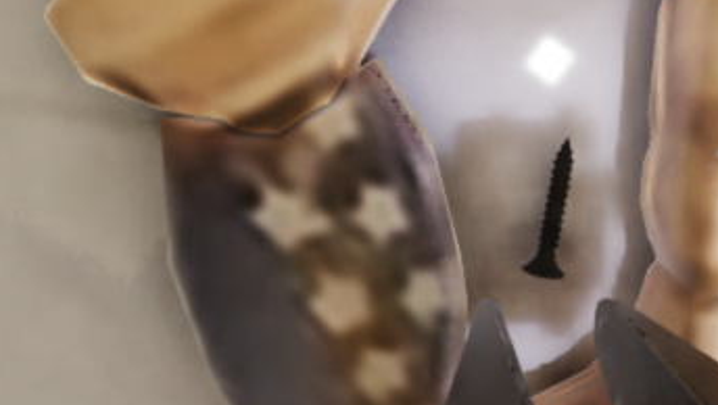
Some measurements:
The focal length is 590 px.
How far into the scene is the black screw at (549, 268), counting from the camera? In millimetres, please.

99 mm

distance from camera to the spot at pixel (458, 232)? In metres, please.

0.11 m

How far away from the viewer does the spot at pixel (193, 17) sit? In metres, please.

0.07 m

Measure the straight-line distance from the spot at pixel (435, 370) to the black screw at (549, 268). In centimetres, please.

3 cm

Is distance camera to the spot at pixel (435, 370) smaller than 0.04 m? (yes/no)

no

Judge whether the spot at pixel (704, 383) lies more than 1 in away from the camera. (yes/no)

yes

